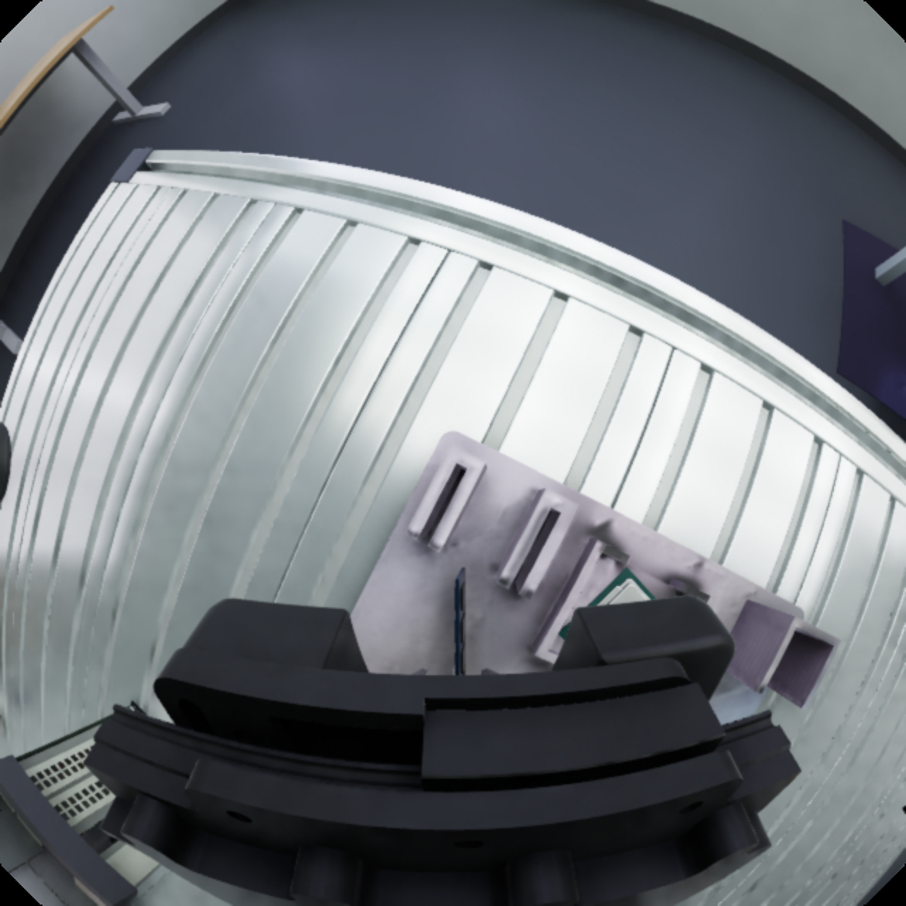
Prompt: How much farther forward along the gripper's axis is the spot at pixel (579,382) than the fingertips?
[1] 37 mm [2] 73 mm
Response: [2] 73 mm

Prompt: aim check on the spot at pixel (579,382), tolerance 50 mm
[1] No [2] Yes
Response: [1] No

Prompt: What movement along the gripper's own three axes takes its tips to the spot at pixel (633,279)?
[1] right: 90 mm, up: 149 mm, forward: 95 mm [2] left: 90 mm, up: 149 mm, forward: 95 mm [3] right: 90 mm, down: 149 mm, forward: 95 mm [4] left: 90 mm, down: 149 mm, forward: 95 mm
Response: [1] right: 90 mm, up: 149 mm, forward: 95 mm

Prompt: can u tell if the spot at pixel (48,697) is left or right of gripper
[1] right [2] left
Response: [2] left

Prompt: How far forward along the tool axis does the spot at pixel (48,697) sit relative to the gripper's fingertips?
Response: 7 mm

